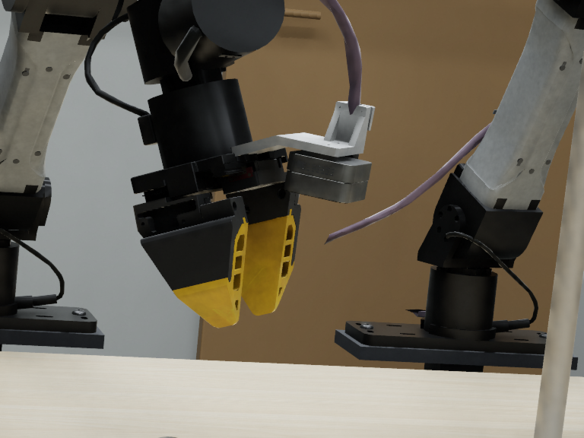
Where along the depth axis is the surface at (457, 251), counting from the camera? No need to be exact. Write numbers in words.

Five feet

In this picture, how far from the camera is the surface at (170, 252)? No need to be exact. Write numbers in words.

Four feet

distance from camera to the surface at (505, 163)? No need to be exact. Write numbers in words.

Five feet

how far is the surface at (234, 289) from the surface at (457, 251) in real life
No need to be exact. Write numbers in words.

Two feet

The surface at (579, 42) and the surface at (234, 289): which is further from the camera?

The surface at (579, 42)

